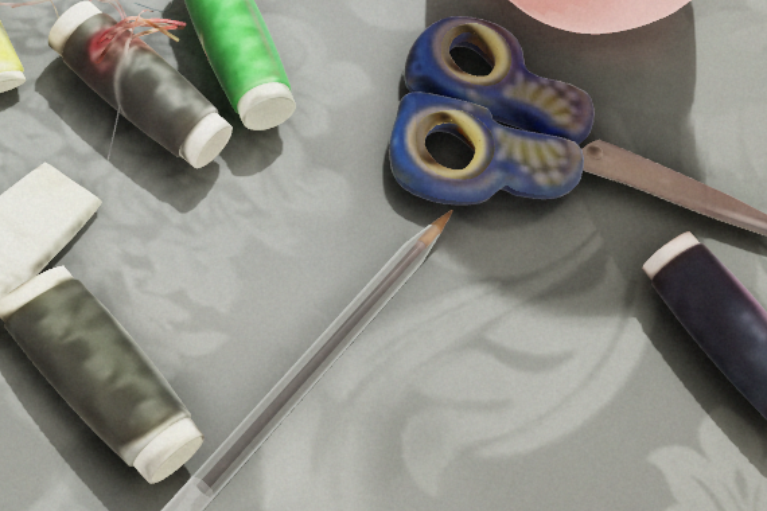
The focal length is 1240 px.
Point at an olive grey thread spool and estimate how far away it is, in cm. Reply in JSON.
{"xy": [89, 346], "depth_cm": 30.1}
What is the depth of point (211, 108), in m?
0.345
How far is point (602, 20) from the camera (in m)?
0.391
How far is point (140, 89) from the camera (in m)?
0.344
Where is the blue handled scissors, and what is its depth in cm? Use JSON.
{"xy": [514, 159], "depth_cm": 36.3}
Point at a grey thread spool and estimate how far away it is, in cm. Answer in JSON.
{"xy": [125, 84], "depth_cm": 34.5}
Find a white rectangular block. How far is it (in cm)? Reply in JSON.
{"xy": [23, 248], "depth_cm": 32.3}
